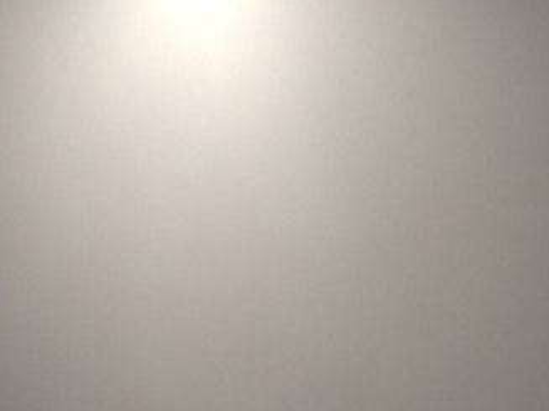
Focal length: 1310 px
**Question:** Say how far the spot at pixel (98, 49) is from the spot at pixel (54, 376). Measure in feet. Number only.
**Answer:** 2.3

**Question:** Where along the depth axis is the spot at pixel (98, 49), counting from the camera in feet? Number only.
**Answer:** 8.9

**Question:** From the spot at pixel (444, 17), how far is the spot at pixel (543, 391) in feet? Number only.
**Answer:** 2.0

**Question:** From the spot at pixel (259, 326), how far is the spot at pixel (203, 5) in feet? Number only.
**Answer:** 2.0

**Question:** please estimate depth for the spot at pixel (444, 17)
Measure in feet. Number only.
**Answer:** 7.1

**Question:** How far into the scene is the spot at pixel (203, 5), counting from the camera in feet? Number only.
**Answer:** 8.2

